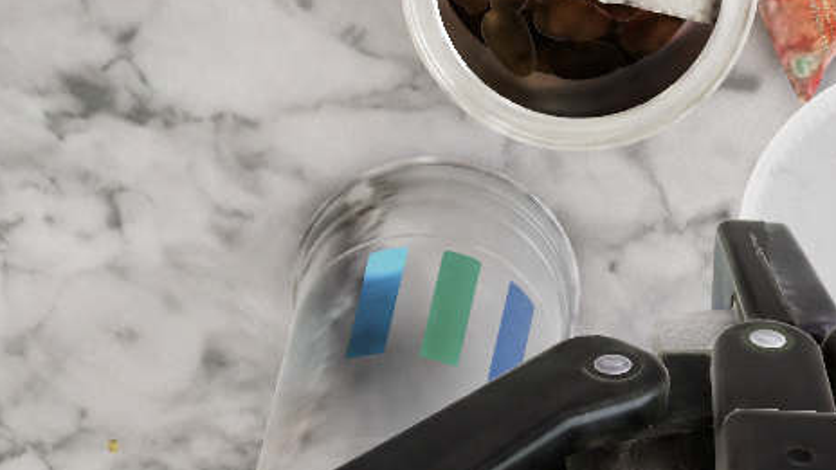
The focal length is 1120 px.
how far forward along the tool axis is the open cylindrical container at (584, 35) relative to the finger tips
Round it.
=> Around 16 centimetres forward.
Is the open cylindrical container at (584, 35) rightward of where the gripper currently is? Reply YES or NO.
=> NO.
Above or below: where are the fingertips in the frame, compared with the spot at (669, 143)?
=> The fingertips appear below the spot at (669, 143) in the frame.
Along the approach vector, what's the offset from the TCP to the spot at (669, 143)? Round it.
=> Roughly 18 centimetres ahead of the tips.
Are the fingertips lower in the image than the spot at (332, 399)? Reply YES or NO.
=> NO.
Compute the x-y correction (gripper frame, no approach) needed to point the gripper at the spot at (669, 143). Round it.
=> Move the gripper 1 centimetre right and 4 centimetres down.
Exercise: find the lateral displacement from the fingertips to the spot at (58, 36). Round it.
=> Estimate: 18 centimetres left.
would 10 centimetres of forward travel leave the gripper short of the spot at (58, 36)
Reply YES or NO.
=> YES.
